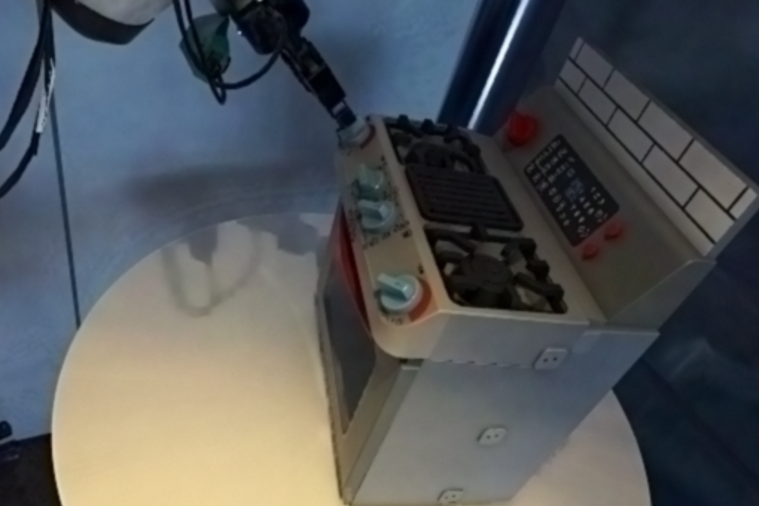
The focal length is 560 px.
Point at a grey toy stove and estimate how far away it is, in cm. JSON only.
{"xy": [566, 271], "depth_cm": 58.1}
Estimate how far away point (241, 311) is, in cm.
93.8
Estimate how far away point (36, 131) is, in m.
0.444
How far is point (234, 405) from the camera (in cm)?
80.3
